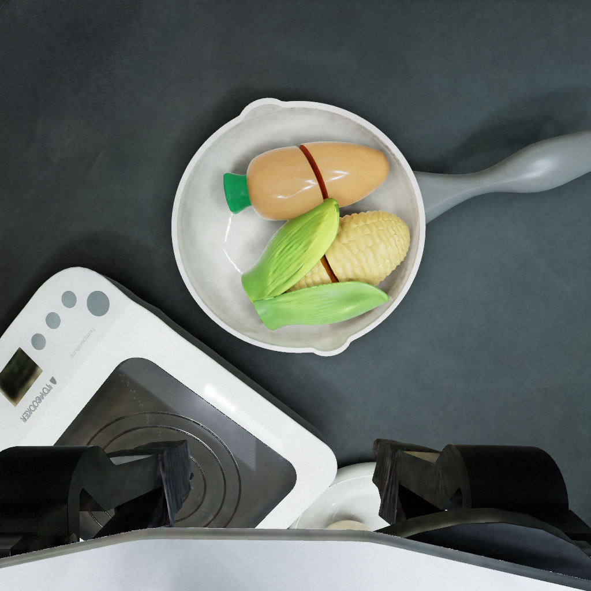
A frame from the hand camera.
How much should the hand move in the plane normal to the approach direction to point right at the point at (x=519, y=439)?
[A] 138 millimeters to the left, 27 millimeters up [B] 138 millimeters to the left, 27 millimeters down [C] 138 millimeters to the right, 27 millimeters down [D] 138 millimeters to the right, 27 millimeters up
C
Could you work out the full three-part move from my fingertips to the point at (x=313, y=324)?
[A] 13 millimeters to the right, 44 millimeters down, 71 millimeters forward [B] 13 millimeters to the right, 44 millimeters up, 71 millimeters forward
B
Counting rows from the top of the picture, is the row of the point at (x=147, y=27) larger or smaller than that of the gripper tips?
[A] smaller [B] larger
A
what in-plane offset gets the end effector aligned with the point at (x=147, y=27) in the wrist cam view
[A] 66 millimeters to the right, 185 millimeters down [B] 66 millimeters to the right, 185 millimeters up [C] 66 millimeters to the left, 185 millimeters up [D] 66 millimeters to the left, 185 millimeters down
C
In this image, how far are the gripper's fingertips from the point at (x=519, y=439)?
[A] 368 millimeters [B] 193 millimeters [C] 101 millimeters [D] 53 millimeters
B
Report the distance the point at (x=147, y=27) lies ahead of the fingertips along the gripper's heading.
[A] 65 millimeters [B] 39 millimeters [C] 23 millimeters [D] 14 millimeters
A
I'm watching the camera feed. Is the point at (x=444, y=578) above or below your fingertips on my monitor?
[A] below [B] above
A
